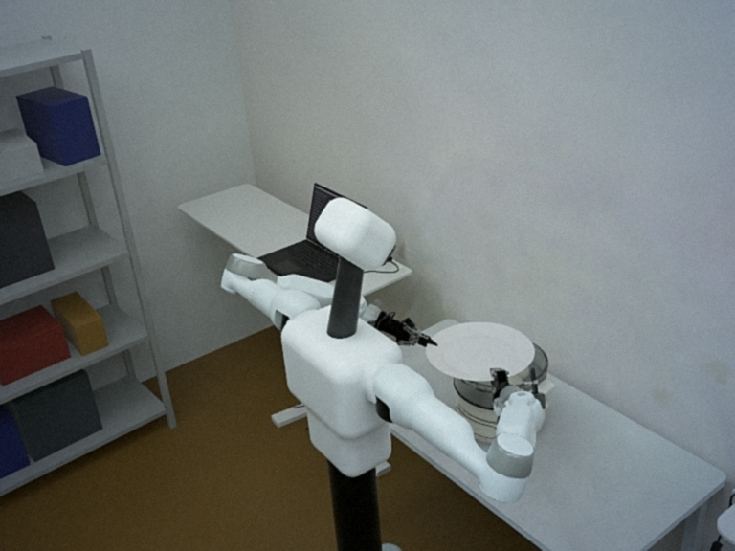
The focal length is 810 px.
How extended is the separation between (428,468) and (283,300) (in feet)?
5.39

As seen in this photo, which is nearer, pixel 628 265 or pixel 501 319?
pixel 628 265

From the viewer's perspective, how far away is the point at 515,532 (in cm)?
318.9

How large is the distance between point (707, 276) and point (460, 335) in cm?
72.3

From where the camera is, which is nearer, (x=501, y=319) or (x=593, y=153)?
(x=593, y=153)

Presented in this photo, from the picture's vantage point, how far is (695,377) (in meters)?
2.36

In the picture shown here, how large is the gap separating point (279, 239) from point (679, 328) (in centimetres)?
171.1

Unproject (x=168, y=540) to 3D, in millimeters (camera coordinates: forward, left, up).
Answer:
(3273, 798, -1067)

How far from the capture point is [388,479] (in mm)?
3496

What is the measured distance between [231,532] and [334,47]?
1997 millimetres

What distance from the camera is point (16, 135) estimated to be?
10.548 ft

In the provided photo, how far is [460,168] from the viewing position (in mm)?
2891

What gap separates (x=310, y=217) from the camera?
336.8 cm

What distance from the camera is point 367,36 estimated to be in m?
3.06

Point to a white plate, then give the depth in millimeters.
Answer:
[470, 355], 2405 millimeters

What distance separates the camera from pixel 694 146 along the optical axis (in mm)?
2109

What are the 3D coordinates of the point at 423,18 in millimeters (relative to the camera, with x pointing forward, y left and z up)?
(2779, -191, 876)

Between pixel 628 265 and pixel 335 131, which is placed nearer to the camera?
pixel 628 265
